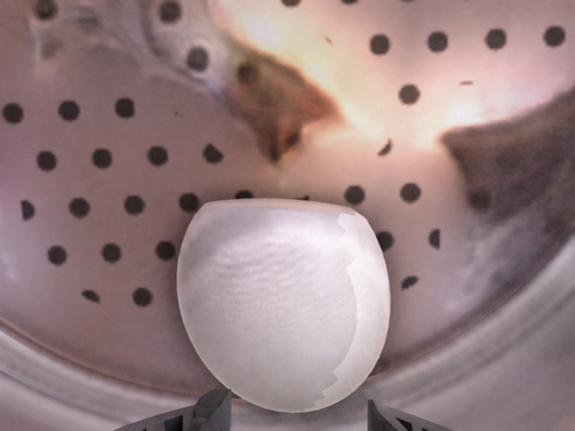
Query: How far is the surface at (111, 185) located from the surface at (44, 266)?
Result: 4.4 cm.
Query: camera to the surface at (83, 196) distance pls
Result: 22.2 cm.
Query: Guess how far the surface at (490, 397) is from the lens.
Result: 20.0 cm.
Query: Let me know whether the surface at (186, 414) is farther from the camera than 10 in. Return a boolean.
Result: False
